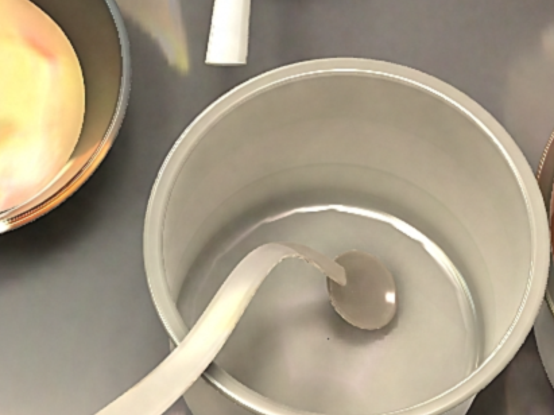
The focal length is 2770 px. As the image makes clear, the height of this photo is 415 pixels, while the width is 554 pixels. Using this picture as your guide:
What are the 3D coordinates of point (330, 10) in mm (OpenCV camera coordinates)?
(21, -76, 1068)

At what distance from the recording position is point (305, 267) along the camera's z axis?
3.366 feet

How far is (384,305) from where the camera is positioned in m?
1.015

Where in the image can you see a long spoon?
(349, 280)

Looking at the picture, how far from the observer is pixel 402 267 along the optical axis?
1.028 meters

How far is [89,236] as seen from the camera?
3.374 feet

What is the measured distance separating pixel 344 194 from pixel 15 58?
5.19 inches

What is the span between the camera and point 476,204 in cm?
98.3

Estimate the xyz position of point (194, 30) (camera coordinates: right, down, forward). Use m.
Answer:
(-0.031, -0.068, 1.062)

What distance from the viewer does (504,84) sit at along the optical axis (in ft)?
3.478

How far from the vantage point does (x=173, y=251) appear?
0.970 meters

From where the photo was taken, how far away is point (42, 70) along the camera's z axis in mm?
1028

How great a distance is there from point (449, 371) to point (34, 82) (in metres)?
0.186
